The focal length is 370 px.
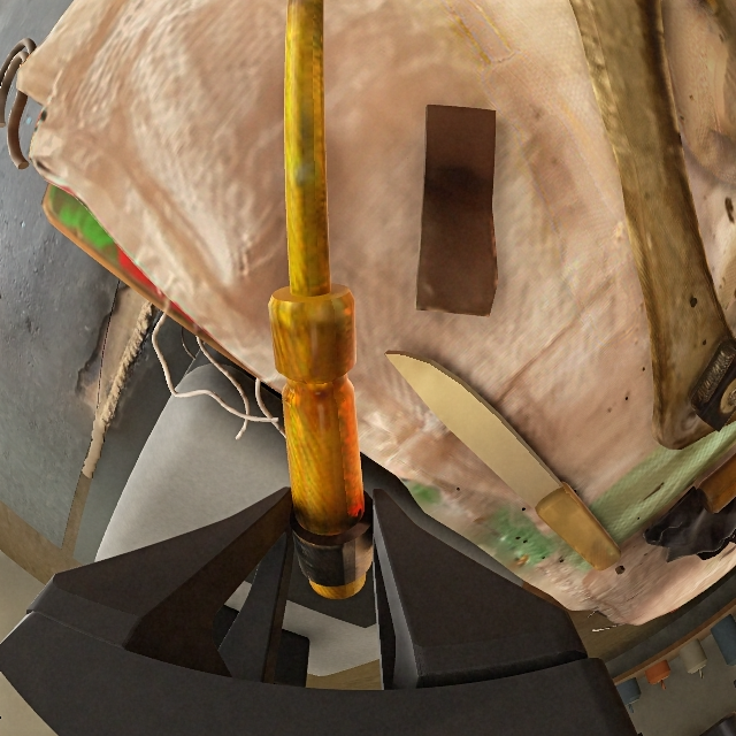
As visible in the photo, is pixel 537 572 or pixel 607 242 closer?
pixel 607 242

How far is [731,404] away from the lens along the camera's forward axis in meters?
0.107

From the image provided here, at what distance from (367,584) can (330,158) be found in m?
0.378

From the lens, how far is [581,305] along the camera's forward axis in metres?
0.113

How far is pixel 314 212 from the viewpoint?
0.206ft

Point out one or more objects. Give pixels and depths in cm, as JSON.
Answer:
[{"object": "yellow screwdriver", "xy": [301, 337], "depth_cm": 6.8}, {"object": "dark brown flat strip", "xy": [442, 258], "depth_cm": 10.3}]

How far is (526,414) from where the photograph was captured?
132 mm

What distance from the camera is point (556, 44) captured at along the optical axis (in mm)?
74

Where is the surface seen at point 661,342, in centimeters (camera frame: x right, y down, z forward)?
(11.1, -1.0, 11.1)

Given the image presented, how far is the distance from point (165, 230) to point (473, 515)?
0.166 meters

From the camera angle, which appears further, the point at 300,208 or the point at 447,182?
the point at 447,182

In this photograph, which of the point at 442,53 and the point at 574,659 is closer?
the point at 574,659

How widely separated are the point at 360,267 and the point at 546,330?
66 millimetres

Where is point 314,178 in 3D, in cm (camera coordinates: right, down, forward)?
(-0.9, -3.3, 6.0)

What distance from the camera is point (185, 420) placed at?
10.44 inches

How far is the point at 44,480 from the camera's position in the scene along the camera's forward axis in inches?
22.81

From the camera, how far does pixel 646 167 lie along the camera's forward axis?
8.3cm
